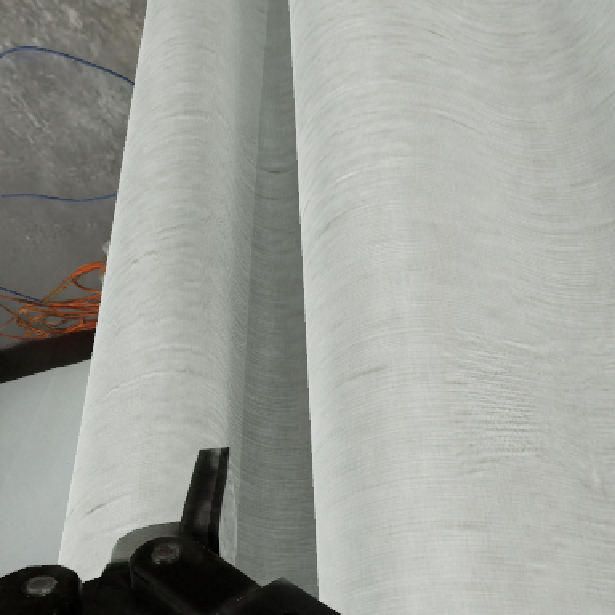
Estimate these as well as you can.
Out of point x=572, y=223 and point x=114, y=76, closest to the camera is point x=572, y=223.
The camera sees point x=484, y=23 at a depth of 44.7 centimeters.
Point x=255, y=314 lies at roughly 50.1 centimeters from the camera.
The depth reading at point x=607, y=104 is 38.4 centimeters.
